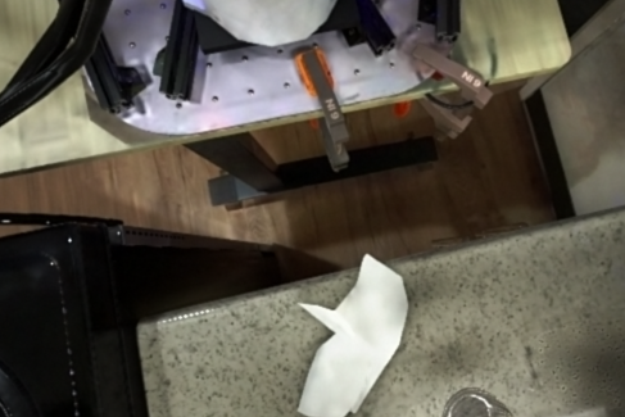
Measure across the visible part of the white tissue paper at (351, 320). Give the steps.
Physical size ≈ 14.7 cm
Endpoints: (299, 404), (386, 266)
Apparent size = sqrt((386 - 299)^2 + (404 - 266)^2) = 163 px
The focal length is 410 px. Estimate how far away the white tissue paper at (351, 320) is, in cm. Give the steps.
Depth = focal length * physical size / apparent size = 410 * 14.7 / 163 = 37.0 cm
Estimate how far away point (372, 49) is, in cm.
45.5
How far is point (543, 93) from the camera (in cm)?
122.7
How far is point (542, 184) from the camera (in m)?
1.299
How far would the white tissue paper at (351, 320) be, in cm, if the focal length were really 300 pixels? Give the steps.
Depth = focal length * physical size / apparent size = 300 * 14.7 / 163 = 27.1 cm
